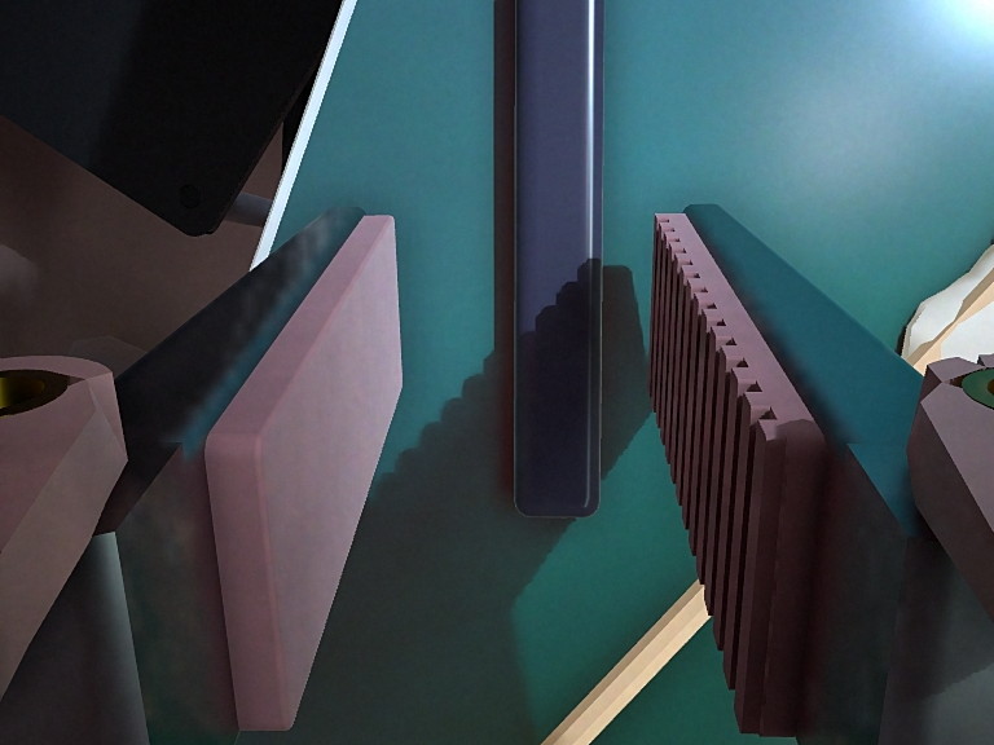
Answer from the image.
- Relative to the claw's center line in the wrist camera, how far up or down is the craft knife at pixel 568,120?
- 17 mm up in the wrist view.
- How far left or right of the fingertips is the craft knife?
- 5 mm to the right.
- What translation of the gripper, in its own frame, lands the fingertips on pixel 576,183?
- Shift 6 mm to the right, 11 mm up and 12 mm forward.
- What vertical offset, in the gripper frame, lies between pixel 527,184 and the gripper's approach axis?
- Approximately 11 mm up.
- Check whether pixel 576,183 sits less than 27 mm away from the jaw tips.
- Yes
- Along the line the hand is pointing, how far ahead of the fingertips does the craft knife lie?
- It's 14 mm.
